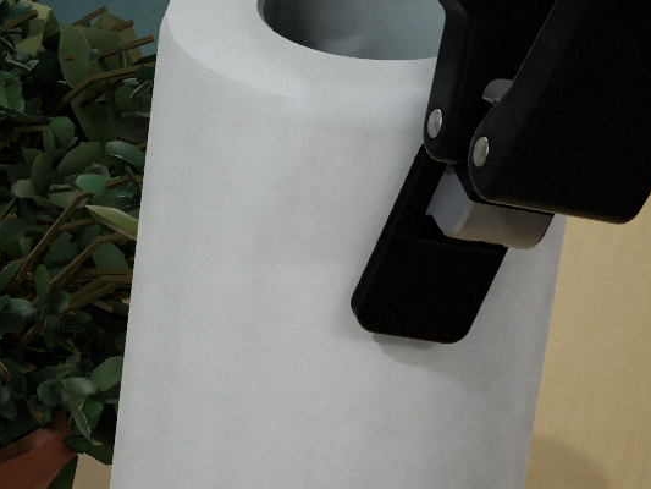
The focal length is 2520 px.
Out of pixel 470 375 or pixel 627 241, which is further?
pixel 627 241

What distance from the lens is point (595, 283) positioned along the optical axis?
114.3 cm

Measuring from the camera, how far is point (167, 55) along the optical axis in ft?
1.435

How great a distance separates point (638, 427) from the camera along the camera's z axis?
105.1cm

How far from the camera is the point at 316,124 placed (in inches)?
16.67

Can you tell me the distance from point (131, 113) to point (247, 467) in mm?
406

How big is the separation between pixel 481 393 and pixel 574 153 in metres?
0.087

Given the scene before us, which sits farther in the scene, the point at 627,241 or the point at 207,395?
the point at 627,241

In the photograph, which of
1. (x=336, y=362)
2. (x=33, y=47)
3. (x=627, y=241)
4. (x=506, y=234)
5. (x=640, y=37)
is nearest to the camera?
(x=640, y=37)

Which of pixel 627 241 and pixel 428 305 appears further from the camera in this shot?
pixel 627 241

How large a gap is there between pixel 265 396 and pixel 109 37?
16.36 inches

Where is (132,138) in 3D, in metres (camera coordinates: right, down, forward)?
(-0.064, -0.035, 0.830)

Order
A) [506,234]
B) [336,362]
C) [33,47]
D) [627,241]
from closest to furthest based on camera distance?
[506,234] → [336,362] → [33,47] → [627,241]

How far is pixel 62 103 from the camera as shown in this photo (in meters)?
0.824

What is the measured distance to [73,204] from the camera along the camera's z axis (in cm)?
75.8

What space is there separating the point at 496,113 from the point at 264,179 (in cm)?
5.2

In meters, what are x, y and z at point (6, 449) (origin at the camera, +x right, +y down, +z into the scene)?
(-0.106, 0.068, 0.835)

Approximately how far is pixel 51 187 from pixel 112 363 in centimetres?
7.9

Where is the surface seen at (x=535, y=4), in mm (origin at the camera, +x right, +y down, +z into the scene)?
(34, -39, 413)

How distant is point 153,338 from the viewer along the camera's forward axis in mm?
465

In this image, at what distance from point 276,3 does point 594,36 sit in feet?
0.303

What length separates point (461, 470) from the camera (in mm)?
476

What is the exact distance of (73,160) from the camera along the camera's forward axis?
0.801 m
